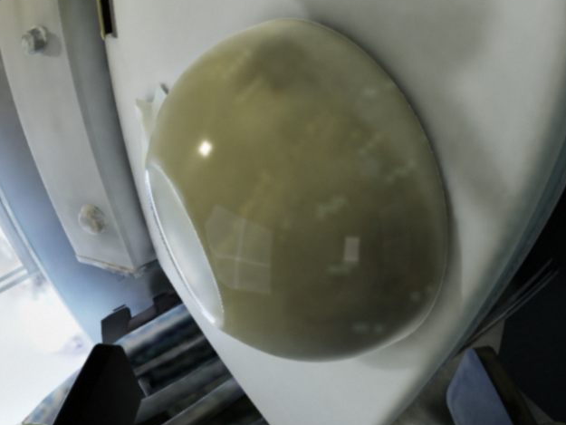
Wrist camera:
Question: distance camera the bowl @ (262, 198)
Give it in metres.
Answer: about 0.079 metres

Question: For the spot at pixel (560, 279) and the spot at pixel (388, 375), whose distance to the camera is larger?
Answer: the spot at pixel (560, 279)

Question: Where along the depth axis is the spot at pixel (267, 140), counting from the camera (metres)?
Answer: about 0.078 metres

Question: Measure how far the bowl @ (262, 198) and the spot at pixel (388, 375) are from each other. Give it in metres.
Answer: about 0.104 metres

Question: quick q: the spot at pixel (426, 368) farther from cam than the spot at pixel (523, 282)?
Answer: no

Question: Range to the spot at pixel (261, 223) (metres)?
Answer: about 0.080 metres

